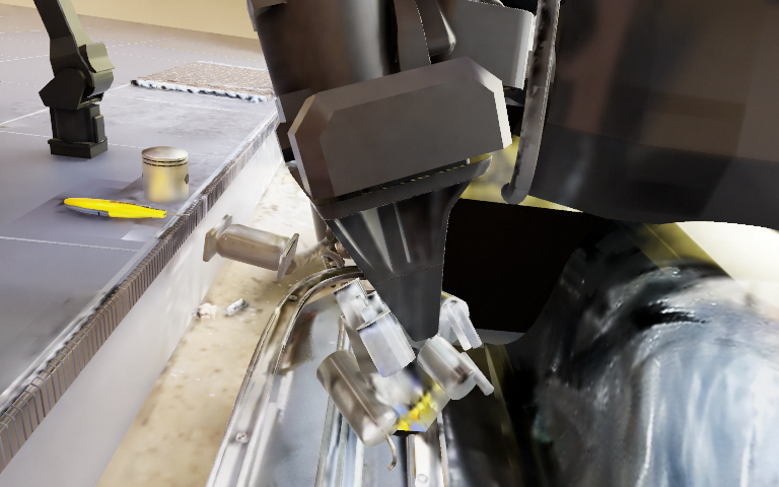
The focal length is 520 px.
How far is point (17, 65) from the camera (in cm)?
148.2
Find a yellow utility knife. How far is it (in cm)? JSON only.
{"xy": [94, 209], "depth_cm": 63.0}
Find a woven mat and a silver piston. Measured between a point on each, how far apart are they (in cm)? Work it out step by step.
Woven mat: at (246, 85), depth ≈ 161.5 cm
Silver piston: at (163, 171), depth ≈ 68.8 cm
Difference in the image plane ≈ 42.2 cm
Depth difference = 161.5 − 68.8 = 92.7 cm
Straight-line distance = √(difference in the image plane² + depth difference²) = √(42.2² + 92.7²) = 101.9 cm
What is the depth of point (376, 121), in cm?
13.8
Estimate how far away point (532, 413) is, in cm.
29.3
